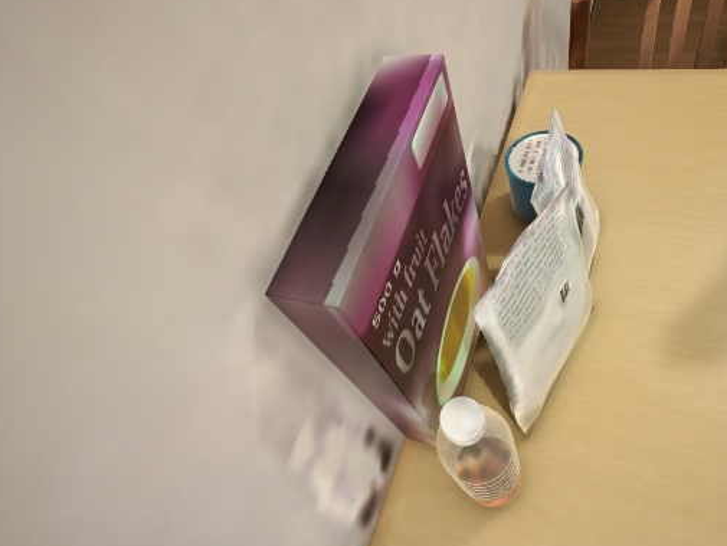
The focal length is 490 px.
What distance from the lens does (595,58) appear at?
181.5cm

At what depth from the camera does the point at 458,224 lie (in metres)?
0.418

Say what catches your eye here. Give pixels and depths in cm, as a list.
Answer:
- white plastic pouch [539, 304]: 40.2 cm
- cereal box [386, 186]: 28.0 cm
- clear bottle [484, 466]: 34.0 cm

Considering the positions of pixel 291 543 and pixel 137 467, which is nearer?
pixel 137 467

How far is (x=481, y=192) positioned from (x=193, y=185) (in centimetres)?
53.5

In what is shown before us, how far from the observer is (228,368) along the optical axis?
263 millimetres

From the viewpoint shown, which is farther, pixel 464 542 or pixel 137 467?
pixel 464 542

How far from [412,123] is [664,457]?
1.247ft

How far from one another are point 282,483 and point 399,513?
0.662 ft

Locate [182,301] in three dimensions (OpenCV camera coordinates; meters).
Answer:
(-0.083, 0.013, 0.229)

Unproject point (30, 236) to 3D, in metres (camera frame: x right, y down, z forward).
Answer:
(-0.110, -0.012, 0.168)

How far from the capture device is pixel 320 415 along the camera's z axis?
0.359m

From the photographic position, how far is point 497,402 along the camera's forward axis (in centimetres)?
50.4

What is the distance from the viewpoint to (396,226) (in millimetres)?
299

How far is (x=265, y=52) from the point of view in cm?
25.5

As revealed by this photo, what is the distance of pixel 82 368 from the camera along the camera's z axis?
0.191m

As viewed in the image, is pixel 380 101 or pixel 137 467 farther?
pixel 380 101

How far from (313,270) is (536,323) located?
0.756ft
